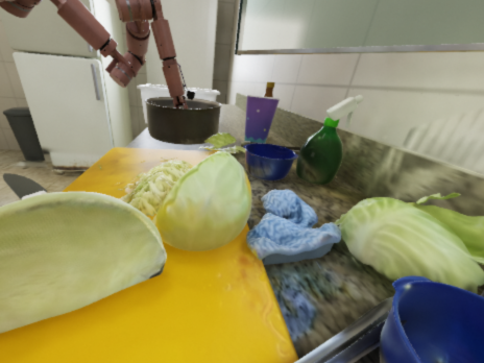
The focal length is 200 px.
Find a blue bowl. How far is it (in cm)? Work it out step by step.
Location: (280, 165)
Endpoints: (245, 161), (293, 161)
Apparent size = 293 - 245 = 48 px
Real size: about 9.8 cm
Distance = focal length * real size / apparent size = 200 * 9.8 / 48 = 40.8 cm
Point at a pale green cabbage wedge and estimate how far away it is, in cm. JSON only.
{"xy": [219, 195], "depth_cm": 20.7}
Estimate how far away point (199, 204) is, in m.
0.198
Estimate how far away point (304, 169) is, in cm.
43.1
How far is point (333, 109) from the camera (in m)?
0.390
